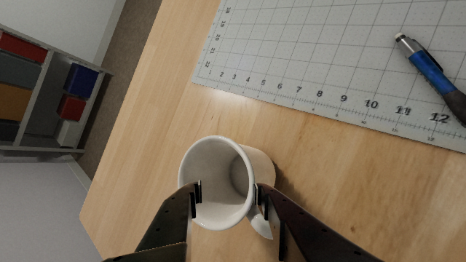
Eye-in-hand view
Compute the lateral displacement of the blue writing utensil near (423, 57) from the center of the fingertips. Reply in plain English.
Measured sideways from the fingers, the position of the blue writing utensil near (423, 57) is 7.0 in to the right.
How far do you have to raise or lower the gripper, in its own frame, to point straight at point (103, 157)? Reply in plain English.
In the gripper's frame, the vertical correction needed to align with point (103, 157) is 3.2 in down.
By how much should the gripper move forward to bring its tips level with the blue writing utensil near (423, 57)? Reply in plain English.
The gripper's remaining advance to be level with the blue writing utensil near (423, 57) is 2.7 in.
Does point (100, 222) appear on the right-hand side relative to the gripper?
No
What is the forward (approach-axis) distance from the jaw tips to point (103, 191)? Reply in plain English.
Looking down the gripper's axis, the fingertips are behind point (103, 191) by 10.1 in.
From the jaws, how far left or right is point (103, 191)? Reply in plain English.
For the fingers to line up with point (103, 191), the hand should shift 11.7 in to the left.
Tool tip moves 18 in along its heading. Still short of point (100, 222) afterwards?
No
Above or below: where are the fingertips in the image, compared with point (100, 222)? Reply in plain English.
In the image, the fingertips are above point (100, 222).
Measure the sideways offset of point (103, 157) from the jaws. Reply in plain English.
The left/right displacement of point (103, 157) relative to the tool tip is 12.6 in to the left.
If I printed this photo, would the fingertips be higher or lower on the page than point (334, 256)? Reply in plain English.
The fingertips are higher in the photo.
